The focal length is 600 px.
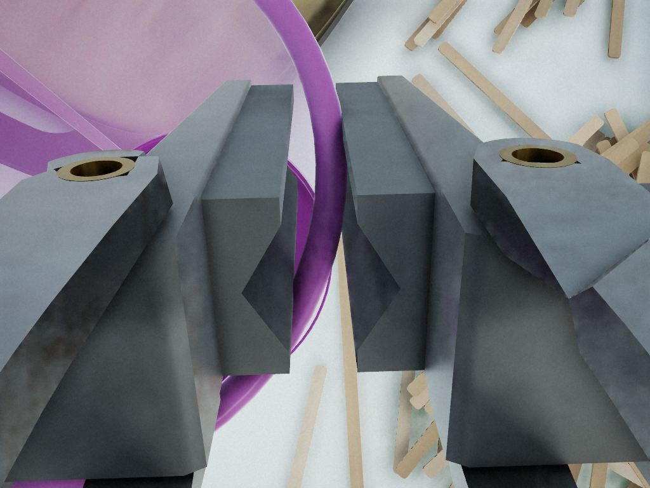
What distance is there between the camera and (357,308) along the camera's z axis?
72 mm

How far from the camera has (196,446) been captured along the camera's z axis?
0.055 metres

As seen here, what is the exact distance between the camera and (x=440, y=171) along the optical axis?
6.1cm

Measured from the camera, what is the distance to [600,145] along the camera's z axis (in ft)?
0.825

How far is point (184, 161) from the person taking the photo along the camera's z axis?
66mm

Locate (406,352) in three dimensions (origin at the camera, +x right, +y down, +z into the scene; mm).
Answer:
(9, 12, 66)

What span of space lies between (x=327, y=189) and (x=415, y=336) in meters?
0.027

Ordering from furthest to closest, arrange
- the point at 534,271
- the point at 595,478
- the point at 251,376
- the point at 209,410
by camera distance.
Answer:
the point at 595,478
the point at 251,376
the point at 209,410
the point at 534,271

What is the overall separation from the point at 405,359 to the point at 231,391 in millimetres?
26

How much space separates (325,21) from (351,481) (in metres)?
0.203

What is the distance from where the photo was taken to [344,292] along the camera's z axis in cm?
25.8

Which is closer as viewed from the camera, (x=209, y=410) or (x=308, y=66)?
(x=209, y=410)

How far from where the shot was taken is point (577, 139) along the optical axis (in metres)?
0.251

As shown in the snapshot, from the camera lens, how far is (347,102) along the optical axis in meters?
0.093

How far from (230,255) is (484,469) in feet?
0.104

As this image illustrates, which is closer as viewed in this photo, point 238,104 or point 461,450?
point 461,450

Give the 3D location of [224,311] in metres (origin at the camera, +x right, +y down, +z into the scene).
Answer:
(-0.011, 0.007, 0.063)
